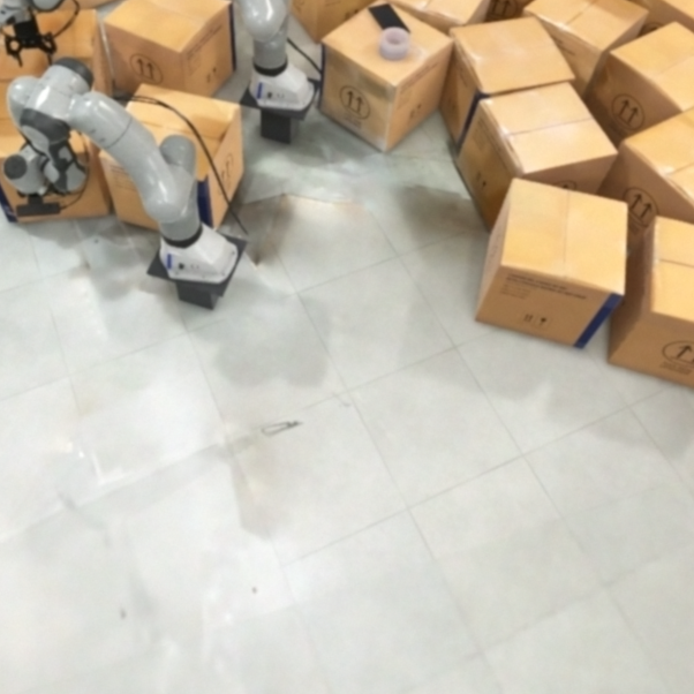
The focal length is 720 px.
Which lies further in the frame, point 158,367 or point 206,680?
point 158,367

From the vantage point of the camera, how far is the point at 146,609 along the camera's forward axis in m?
1.805

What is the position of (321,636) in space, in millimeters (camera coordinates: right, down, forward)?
(-68, 682, 1818)

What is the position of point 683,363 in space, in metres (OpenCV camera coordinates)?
(0.941, 0.037, 2.116)

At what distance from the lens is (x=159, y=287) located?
221.8 cm

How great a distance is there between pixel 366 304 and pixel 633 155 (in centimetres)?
94.2

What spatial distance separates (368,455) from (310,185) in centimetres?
97.8

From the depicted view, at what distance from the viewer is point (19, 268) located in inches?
86.89

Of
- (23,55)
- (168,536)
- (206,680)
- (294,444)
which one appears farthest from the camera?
(23,55)

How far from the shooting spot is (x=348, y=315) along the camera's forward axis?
223.1 cm

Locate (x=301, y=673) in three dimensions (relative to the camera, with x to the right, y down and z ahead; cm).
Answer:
(-11.2, 75.0, 177.8)

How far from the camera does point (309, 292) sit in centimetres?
225.7

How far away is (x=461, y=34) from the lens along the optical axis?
2421 mm

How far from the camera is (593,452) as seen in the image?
82.51 inches

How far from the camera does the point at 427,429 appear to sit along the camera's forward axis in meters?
2.082

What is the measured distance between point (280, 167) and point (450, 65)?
2.324 ft

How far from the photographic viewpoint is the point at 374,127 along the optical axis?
2492 mm

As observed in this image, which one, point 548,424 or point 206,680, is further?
point 548,424

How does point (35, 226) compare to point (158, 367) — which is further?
point (35, 226)

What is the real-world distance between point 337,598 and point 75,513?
2.306 feet

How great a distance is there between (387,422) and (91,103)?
116.1 cm

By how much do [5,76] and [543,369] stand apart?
6.330ft

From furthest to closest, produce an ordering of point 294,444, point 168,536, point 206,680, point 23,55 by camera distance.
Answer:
1. point 23,55
2. point 294,444
3. point 168,536
4. point 206,680
